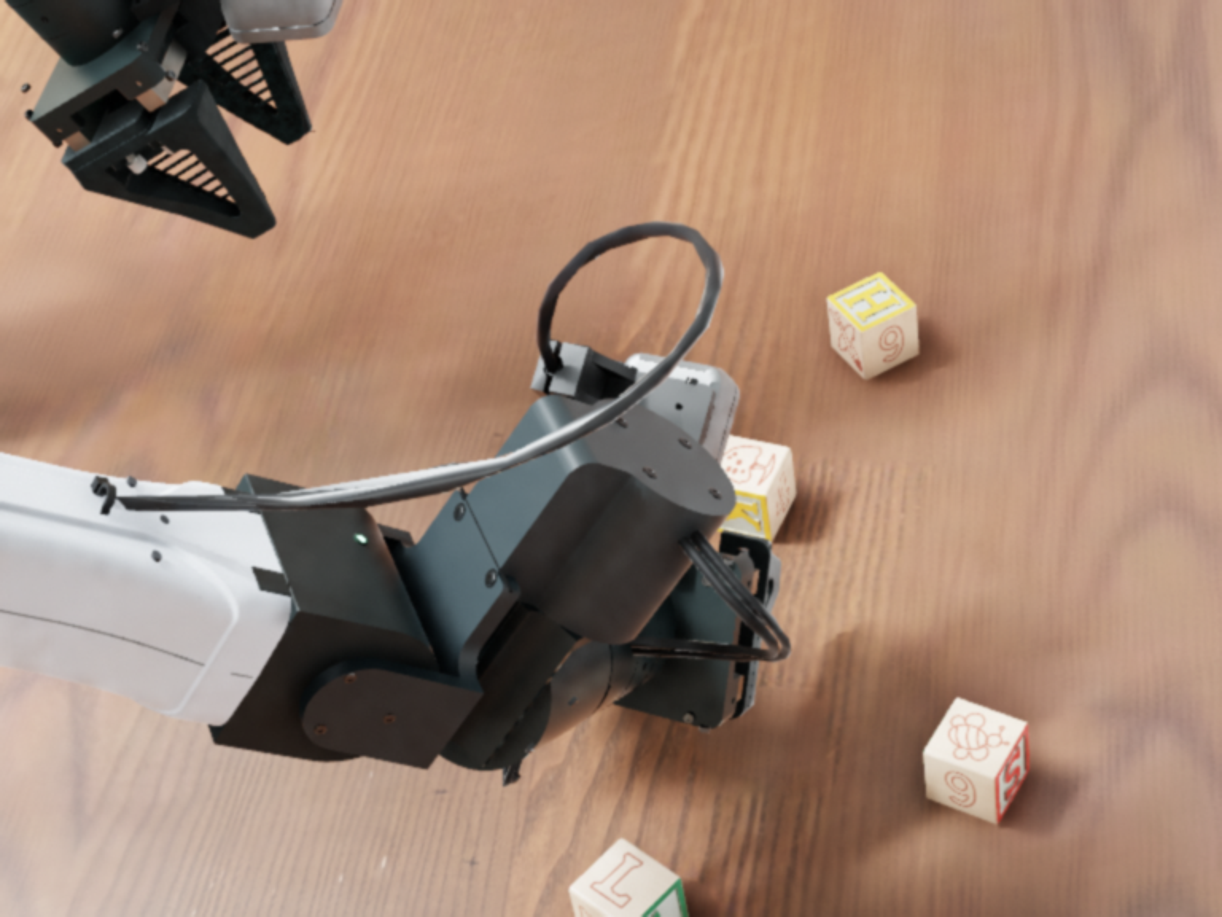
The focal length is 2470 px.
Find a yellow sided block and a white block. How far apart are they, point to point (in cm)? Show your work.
Yellow sided block: pixel (880, 320), depth ~ 109.6 cm
White block: pixel (987, 768), depth ~ 91.5 cm
Offset across the image ~ 17.7 cm
Depth offset = 109.6 - 91.5 = 18.1 cm
Straight-line distance = sqrt(offset across the image**2 + depth offset**2) = sqrt(17.7**2 + 18.1**2) = 25.3 cm
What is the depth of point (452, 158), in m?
1.271
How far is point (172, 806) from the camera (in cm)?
99.3
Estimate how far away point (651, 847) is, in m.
0.947
